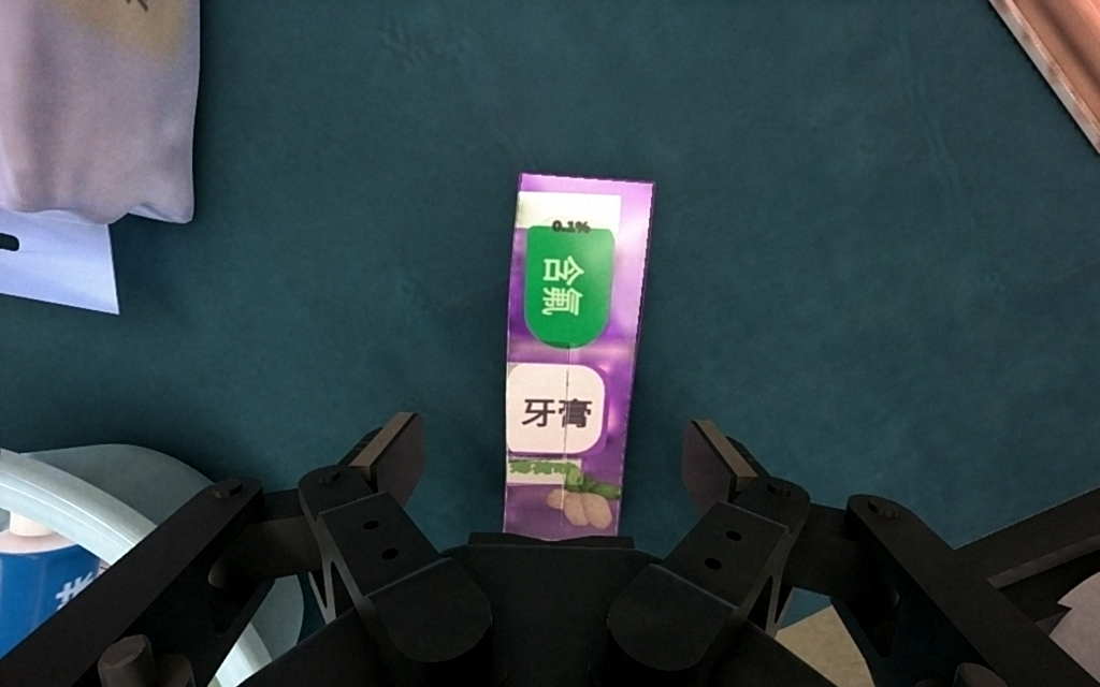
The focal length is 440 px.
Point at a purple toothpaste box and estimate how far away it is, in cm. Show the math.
Pixel: (549, 326)
Endpoints: (507, 351), (635, 364)
Size in pixels = sqrt((635 - 507)^2 + (364 - 351)^2) = 129 px
Actual size: about 5.4 cm
Distance from the camera = focal length * actual size / size in pixels = 440 * 5.4 / 129 = 18.4 cm
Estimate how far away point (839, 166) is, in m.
0.205
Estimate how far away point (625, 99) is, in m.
0.200
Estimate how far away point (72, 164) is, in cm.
15.7
